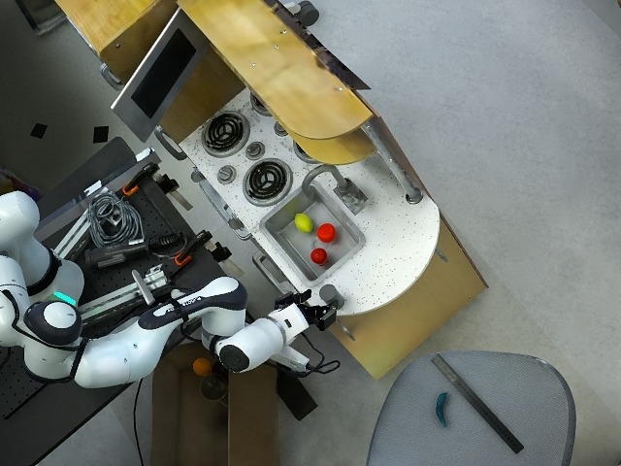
<question>Compare the depth of the grey chair near (544,396) and the spot at (169,414); which is closer to the camera? Tell me briefly.</question>
<answer>The grey chair near (544,396) is nearer.</answer>
<question>Compare the depth of the ruler near (490,416) and the spot at (301,418); which is closer to the camera? Tell me briefly.</question>
<answer>The ruler near (490,416) is nearer.</answer>
<question>What's the depth of the grey cable near (93,206) in this frame? Tell me briefly.</question>
<answer>I'd say 3.85 metres.</answer>
<question>depth from camera for the microwave door near (141,114)
Tell me briefly.</question>
<answer>3.78 metres.</answer>
<question>How far back from the lens is the spot at (360,453)? Tell me briefly.</question>
<answer>Roughly 4.16 metres from the viewpoint.</answer>
<question>Which object, the spot at (99,445) or the spot at (328,230), has more distance to the camera? Tell me briefly.</question>
<answer>The spot at (99,445), by depth.</answer>
<question>Can you tell how far the spot at (34,454) is from the camera? Tell me briefly.</question>
<answer>The depth is 3.69 metres.</answer>
